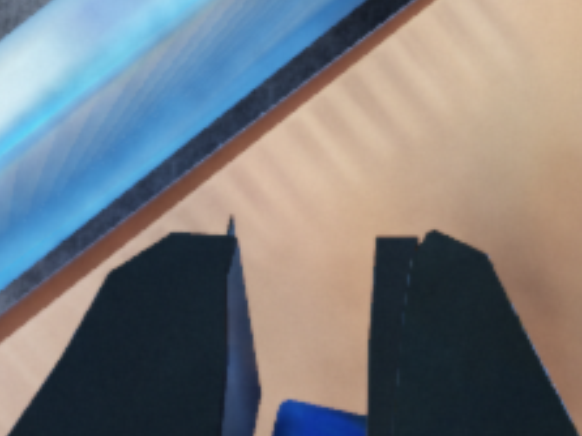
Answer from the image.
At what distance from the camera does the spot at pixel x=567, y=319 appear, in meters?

around 0.137 m

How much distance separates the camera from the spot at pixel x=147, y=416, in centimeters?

around 7.5 cm

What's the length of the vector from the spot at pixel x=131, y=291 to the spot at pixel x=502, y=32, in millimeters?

around 67 mm

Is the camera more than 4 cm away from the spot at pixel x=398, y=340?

yes

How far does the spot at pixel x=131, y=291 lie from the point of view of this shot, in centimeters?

around 8.7 cm

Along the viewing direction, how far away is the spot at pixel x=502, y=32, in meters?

around 0.129 m

